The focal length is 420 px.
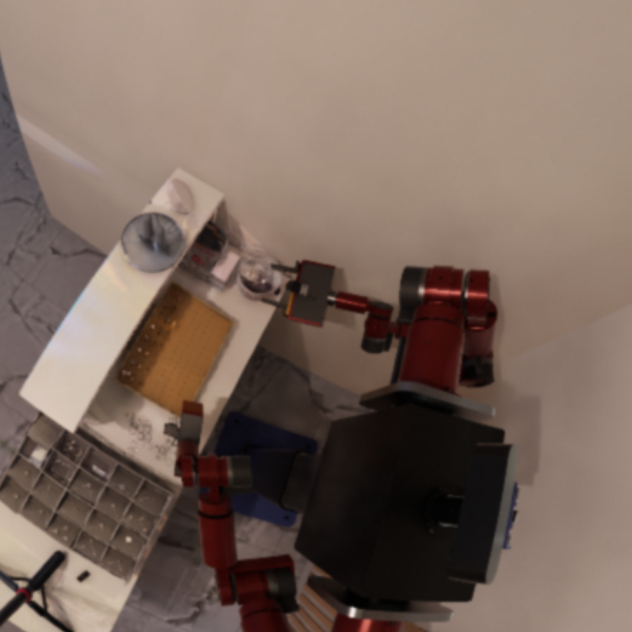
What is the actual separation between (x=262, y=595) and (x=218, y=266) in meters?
0.81

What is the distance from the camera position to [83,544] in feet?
2.54

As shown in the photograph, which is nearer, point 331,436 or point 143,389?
point 331,436

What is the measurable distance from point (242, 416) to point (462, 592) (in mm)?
1364

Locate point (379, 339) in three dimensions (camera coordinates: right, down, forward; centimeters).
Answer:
(15.1, 5.8, 99.4)

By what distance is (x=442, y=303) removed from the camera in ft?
2.39

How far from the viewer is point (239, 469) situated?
677mm

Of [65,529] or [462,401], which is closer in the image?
[462,401]

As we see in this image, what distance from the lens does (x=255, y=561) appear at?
0.72 m

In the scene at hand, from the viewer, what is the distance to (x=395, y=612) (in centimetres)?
48.2

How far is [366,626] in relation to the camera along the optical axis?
0.51 metres

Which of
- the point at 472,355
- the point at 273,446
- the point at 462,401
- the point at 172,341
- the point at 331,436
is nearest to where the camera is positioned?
the point at 462,401

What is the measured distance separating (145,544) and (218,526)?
34.0cm

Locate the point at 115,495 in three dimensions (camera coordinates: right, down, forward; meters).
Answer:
(-0.463, 0.442, 0.848)

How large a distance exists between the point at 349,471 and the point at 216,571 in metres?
0.32

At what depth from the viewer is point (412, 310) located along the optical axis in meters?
0.79

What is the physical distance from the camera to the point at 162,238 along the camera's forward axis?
2.743 ft
